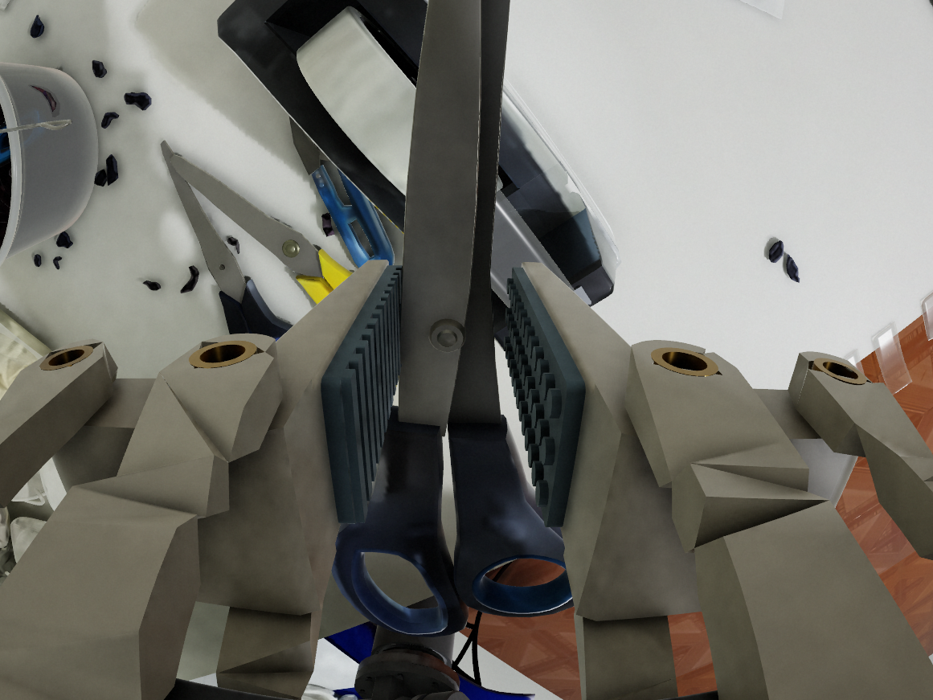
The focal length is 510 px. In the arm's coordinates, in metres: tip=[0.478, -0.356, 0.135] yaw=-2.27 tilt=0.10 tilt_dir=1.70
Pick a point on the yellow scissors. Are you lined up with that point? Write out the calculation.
Yellow scissors: pixel (324, 270)
Where the gripper would land: (469, 234)
Offset right in the image ≈ -0.083 m
Offset up in the image ≈ -0.041 m
Image right, in the arm's axes = (cos(yaw), sin(yaw)) = (cos(-2.27), sin(-2.27)) = (-0.644, -0.765)
Image up, in the arm's axes = (-sin(yaw), cos(yaw)) = (0.765, -0.644)
Move = offset right · image right + offset up · image up = -0.083 · (-0.644, -0.765) + (-0.041) · (0.765, -0.644) = (0.022, 0.090) m
Target = tip + move = (0.478, -0.356) + (0.022, 0.090) = (0.500, -0.266) m
Length of the move = √(0.022² + 0.090²) = 0.093 m
Lined up (within 0.02 m)? 0.093 ≥ 0.02, so no
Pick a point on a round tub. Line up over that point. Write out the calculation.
Round tub: pixel (40, 173)
Where the gripper would land: (469, 234)
Offset right in the image ≈ -0.234 m
Offset up in the image ≈ 0.041 m
Image right, in the arm's axes = (cos(yaw), sin(yaw)) = (cos(-2.27), sin(-2.27)) = (-0.644, -0.765)
Image up, in the arm's axes = (-sin(yaw), cos(yaw)) = (0.765, -0.644)
Move = offset right · image right + offset up · image up = -0.234 · (-0.644, -0.765) + 0.041 · (0.765, -0.644) = (0.182, 0.153) m
Target = tip + move = (0.478, -0.356) + (0.182, 0.153) = (0.660, -0.203) m
Length of the move = √(0.182² + 0.153²) = 0.238 m
Lined up before the move (within 0.02 m)? 0.238 ≥ 0.02, so no
